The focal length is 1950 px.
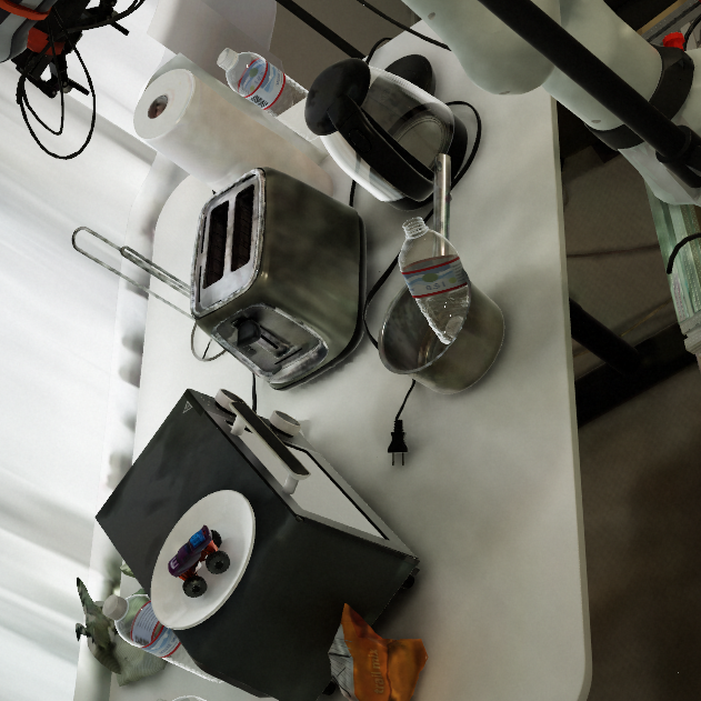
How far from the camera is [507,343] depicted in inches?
93.82

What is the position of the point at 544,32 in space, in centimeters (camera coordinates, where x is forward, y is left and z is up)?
(173.0, -17.2, 28.2)

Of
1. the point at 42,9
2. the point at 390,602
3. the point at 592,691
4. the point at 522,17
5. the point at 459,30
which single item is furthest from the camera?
the point at 592,691

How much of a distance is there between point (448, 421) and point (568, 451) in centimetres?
21.8

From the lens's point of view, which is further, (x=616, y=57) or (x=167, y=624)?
(x=167, y=624)

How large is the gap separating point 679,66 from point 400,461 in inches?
24.23

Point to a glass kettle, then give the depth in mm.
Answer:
(372, 113), 2540 mm

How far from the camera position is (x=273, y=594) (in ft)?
7.232

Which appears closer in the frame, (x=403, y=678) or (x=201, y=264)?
(x=403, y=678)

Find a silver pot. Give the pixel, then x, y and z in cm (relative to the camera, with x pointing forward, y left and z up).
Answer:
(396, 340), at (244.9, -5.7, 1.3)

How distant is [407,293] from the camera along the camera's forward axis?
2.450 meters

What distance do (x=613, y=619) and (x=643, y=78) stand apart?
121.6cm

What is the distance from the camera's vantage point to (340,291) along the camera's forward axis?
8.478 ft

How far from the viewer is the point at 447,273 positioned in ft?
7.740

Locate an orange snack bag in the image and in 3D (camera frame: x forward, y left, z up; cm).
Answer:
(364, 663), at (220.3, -1.6, -35.4)

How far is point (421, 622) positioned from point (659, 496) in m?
0.962

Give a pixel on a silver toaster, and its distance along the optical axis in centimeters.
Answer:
(263, 251), 253.0 centimeters

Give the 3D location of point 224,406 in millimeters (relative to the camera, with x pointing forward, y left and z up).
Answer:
(2448, 157, -70)

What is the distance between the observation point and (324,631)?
2.257 meters

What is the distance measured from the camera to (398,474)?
2417 millimetres

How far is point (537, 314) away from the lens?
2368 mm
